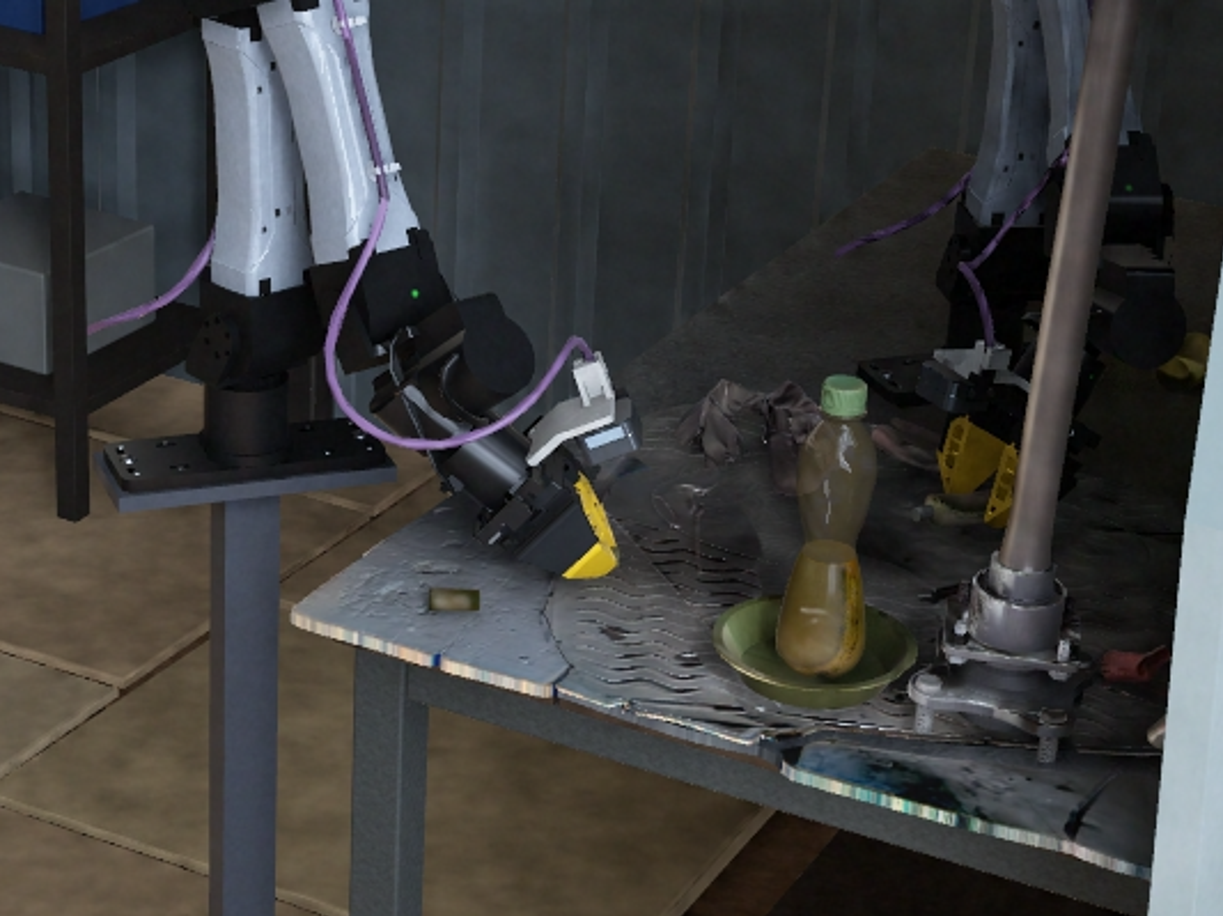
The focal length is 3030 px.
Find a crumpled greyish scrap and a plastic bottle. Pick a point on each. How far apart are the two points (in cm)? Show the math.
Crumpled greyish scrap: pixel (795, 421), depth ≈ 230.5 cm
Plastic bottle: pixel (829, 524), depth ≈ 193.5 cm
Gap across the image ≈ 7.1 cm
Depth gap = 230.5 - 193.5 = 37.0 cm
Total distance = √(gap across the image² + depth gap²) = √(7.1² + 37.0²) = 37.7 cm
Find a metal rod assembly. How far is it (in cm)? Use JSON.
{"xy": [1019, 669], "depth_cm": 190.7}
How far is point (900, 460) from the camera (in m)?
2.304
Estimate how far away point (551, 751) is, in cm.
379.8
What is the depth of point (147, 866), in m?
3.498
